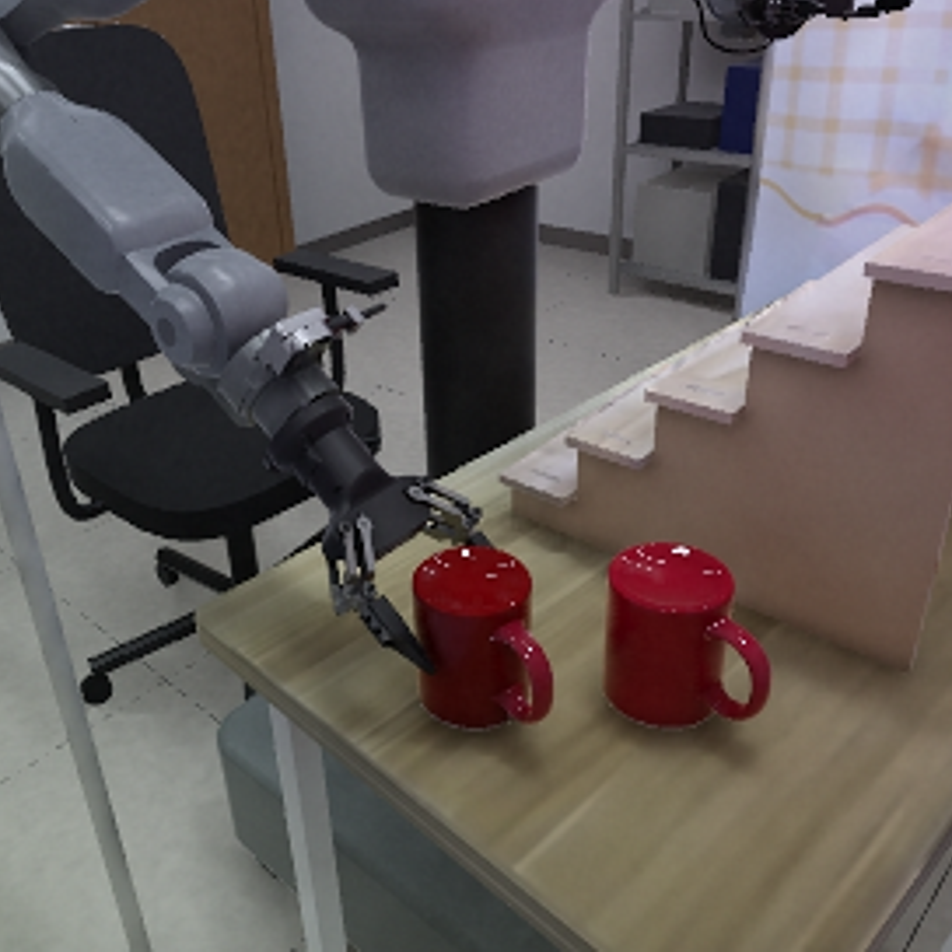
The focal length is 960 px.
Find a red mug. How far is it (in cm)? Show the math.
Position in the image: (491, 666)
Edge pixels: (476, 546), (487, 727)
Span in pixels = sqrt((487 - 476)^2 + (727 - 546)^2) = 181 px
Actual span ≈ 11.9 cm
Depth = focal length * actual span / span in pixels = 960 * 11.9 / 181 = 63.1 cm
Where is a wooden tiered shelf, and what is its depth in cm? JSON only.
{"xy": [859, 362], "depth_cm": 60.4}
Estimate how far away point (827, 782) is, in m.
0.585
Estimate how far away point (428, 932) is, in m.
1.087
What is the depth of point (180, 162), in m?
1.742
